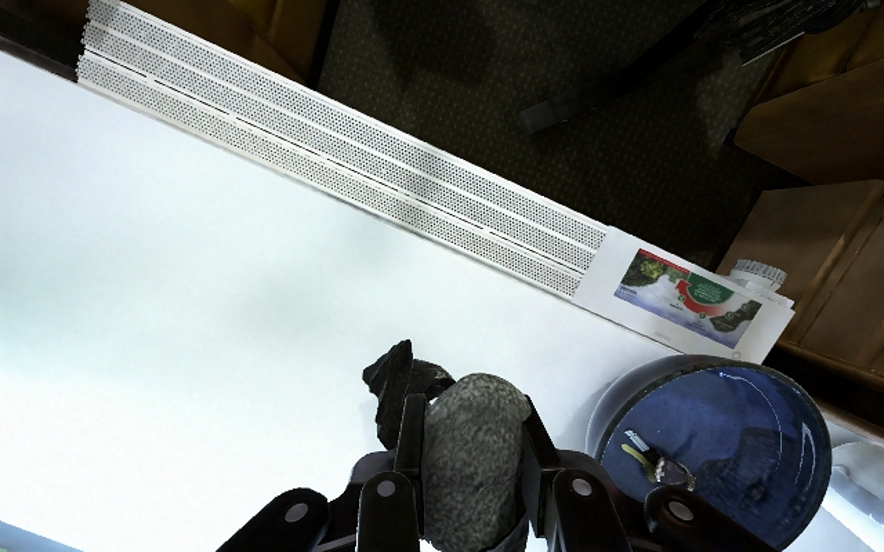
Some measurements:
To aim at the keys, where should the TCP go, across and up or down?

right: 189 mm; down: 151 mm

Along the approach direction, how far is the keys past the fingertips?

approximately 147 mm

